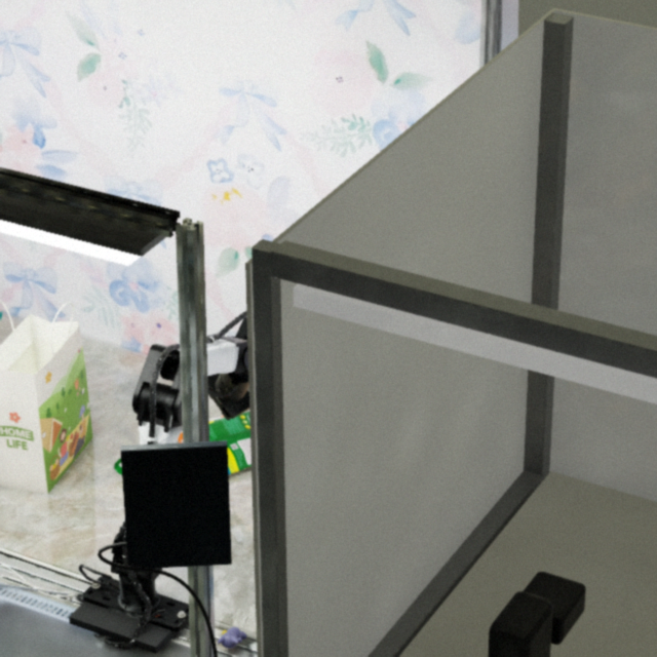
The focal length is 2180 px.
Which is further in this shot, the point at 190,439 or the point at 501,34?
the point at 501,34

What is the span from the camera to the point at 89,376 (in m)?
4.58

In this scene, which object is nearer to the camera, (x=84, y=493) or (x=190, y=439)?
(x=190, y=439)

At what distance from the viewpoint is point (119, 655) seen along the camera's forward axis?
12.387 ft

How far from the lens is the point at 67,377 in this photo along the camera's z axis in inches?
164.85

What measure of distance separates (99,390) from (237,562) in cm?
67.2

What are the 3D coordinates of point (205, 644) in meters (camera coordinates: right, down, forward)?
(-0.194, 0.499, 3.447)

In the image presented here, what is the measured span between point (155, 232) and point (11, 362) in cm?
117.0

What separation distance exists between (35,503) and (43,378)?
0.840ft

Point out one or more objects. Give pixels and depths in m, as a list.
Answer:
- paper bag (39,401): 4.102 m

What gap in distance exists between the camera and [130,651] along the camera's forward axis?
149.01 inches

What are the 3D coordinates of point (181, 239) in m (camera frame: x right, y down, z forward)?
(-0.209, -0.126, 3.093)

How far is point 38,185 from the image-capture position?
3179mm

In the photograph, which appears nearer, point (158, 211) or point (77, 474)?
point (158, 211)

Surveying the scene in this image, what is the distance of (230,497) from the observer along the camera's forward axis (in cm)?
418.9

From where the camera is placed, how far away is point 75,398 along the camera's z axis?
4241 millimetres

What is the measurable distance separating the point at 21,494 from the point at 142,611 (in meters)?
0.48

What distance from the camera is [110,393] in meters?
4.51
